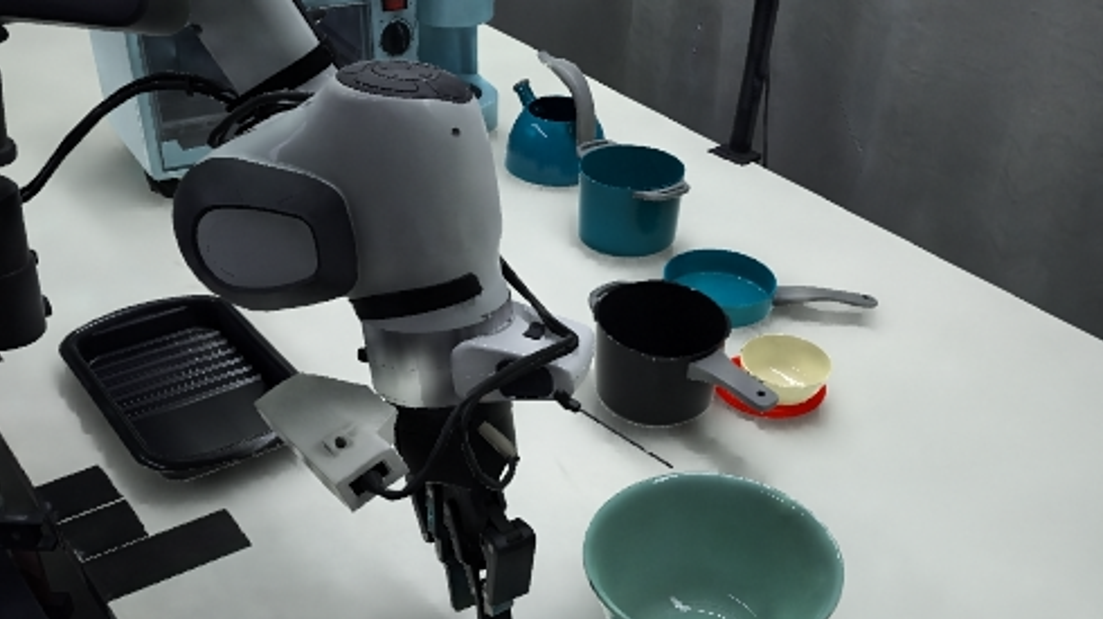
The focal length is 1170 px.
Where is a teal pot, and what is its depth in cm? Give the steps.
Location: (615, 190)
Edges: (578, 199), (681, 199)
Size in the image = 681 - 578 = 103 px
True size ≈ 10.7 cm
Distance = focal length * true size / size in the image = 1170 * 10.7 / 103 = 121.5 cm
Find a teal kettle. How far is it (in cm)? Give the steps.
Location: (534, 131)
Edges: (549, 186), (566, 61)
Size in the image = sqrt((566 - 549)^2 + (186 - 61)^2) = 126 px
True size ≈ 14.0 cm
Distance = focal length * true size / size in the image = 1170 * 14.0 / 126 = 130.0 cm
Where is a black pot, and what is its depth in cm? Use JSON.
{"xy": [647, 377], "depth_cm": 95.8}
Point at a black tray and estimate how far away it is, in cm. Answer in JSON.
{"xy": [199, 365], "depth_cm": 103.5}
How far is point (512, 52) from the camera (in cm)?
171.4
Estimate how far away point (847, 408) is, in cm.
104.3
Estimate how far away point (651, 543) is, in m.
0.819
